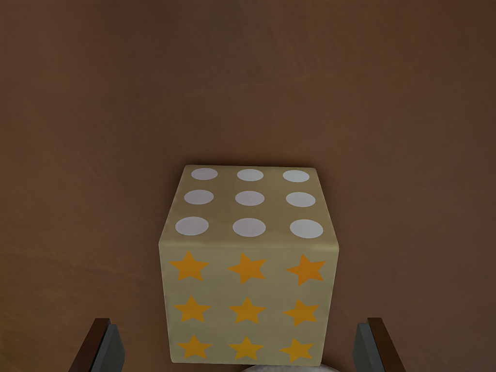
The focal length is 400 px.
(1) which way in the cam pic up or down so the jaws face the puzzle cube
(A) down
(B) up
Solution: B
(2) Pixel 356,220: still ahead of the fingertips after they advance 3.9 centimetres in the direction they face?
(A) No
(B) Yes
Solution: B
(3) Relative to the fingertips, is pixel 126,32 or pixel 184,174 nearer?
(A) pixel 126,32
(B) pixel 184,174
Solution: B
